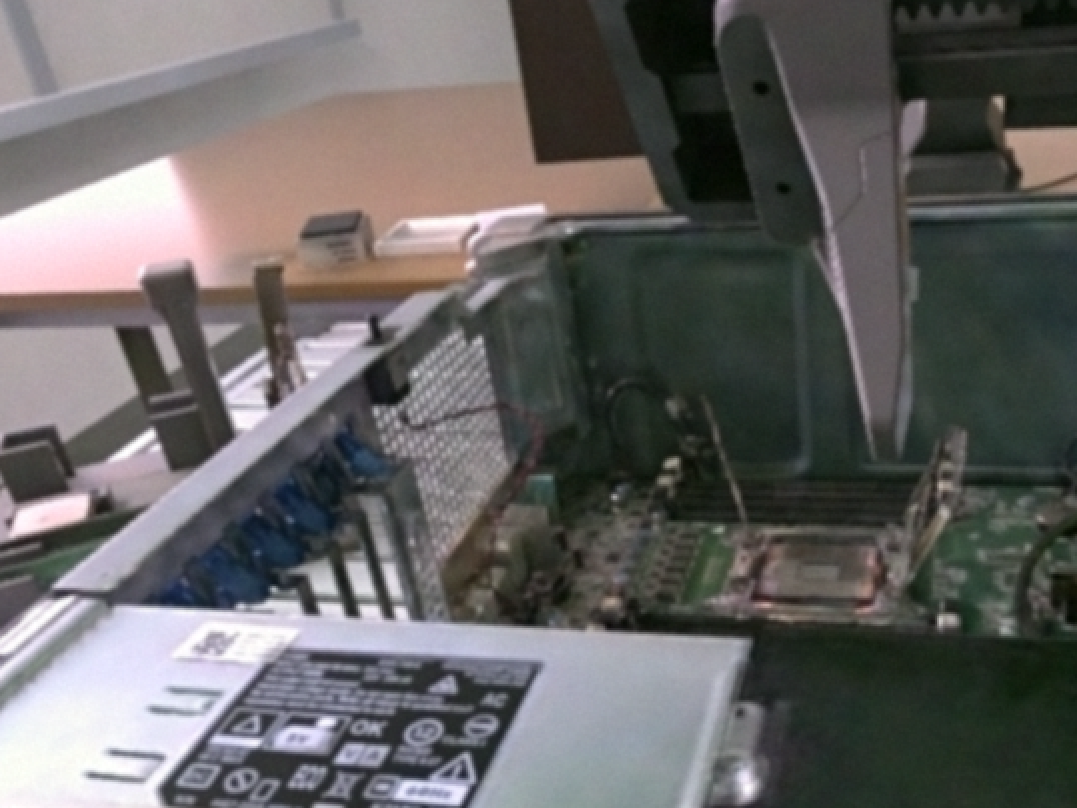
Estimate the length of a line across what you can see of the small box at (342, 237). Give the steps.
Physical size ≈ 10.8 cm
Edge pixels: (296, 244), (374, 233)
Apparent size = sqrt((374 - 296)^2 + (244 - 233)^2) = 79 px
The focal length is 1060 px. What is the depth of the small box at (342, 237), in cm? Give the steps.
Depth = focal length * physical size / apparent size = 1060 * 10.8 / 79 = 144.9 cm
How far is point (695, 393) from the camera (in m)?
0.577
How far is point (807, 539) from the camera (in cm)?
53.6
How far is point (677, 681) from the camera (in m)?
0.221
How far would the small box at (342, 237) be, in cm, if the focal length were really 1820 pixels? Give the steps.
Depth = focal length * physical size / apparent size = 1820 * 10.8 / 79 = 248.8 cm
